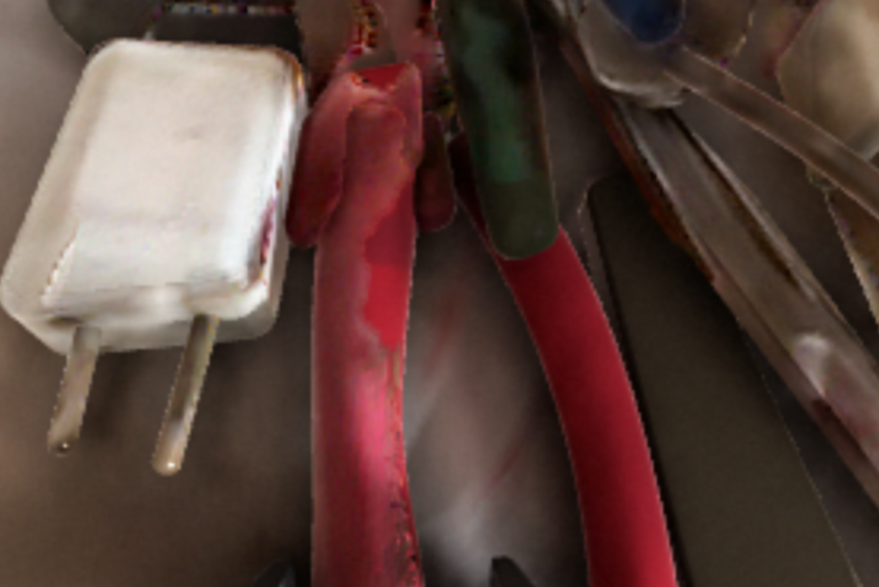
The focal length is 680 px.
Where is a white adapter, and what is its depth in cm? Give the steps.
Position in the image: (176, 214)
Opposite edges: (22, 225), (285, 273)
Size in the image = sqrt((285 - 22)^2 + (273 - 225)^2) = 267 px
Real size: about 4.5 cm
Distance = focal length * real size / size in the image = 680 * 4.5 / 267 = 11.5 cm
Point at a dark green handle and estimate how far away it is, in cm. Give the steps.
Position in the image: (522, 185)
Opposite edges: (454, 104), (539, 87)
Size in the image = sqrt((539 - 454)^2 + (104 - 87)^2) = 87 px
Real size: about 1.6 cm
Distance = focal length * real size / size in the image = 680 * 1.6 / 87 = 12.5 cm
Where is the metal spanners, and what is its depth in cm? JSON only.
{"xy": [753, 268], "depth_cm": 11.8}
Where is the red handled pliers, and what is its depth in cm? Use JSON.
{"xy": [395, 68], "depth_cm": 12.9}
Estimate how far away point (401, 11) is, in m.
0.14
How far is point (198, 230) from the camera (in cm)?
11.4
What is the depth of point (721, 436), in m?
0.11
